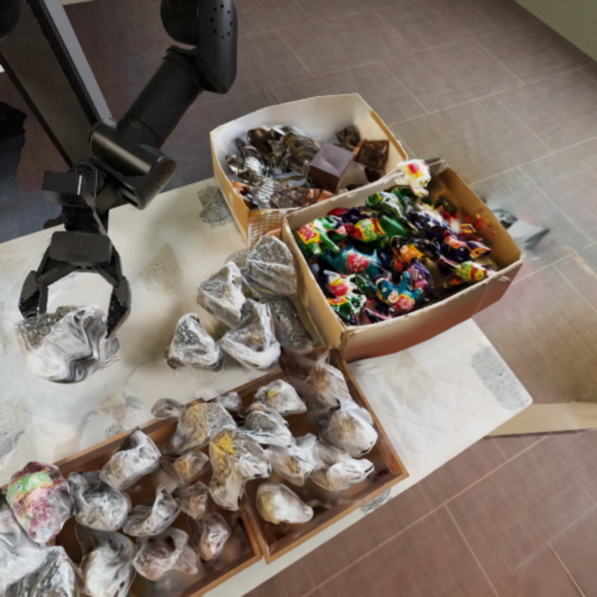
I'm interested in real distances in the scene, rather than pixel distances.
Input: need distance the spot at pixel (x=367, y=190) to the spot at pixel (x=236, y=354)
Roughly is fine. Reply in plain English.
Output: My estimate is 0.4 metres.
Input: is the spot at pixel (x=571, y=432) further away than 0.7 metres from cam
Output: Yep.
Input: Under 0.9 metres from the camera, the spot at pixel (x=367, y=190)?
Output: Yep.
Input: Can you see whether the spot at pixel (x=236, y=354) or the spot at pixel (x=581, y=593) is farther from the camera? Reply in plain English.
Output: The spot at pixel (x=581, y=593) is deeper.
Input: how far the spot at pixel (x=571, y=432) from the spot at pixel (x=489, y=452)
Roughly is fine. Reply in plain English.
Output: Estimated: 0.4 metres.
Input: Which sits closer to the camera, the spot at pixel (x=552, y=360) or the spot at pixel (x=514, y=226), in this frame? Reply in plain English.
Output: Closer: the spot at pixel (x=552, y=360)
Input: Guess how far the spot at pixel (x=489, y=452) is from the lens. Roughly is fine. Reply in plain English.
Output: Looks like 1.3 metres.
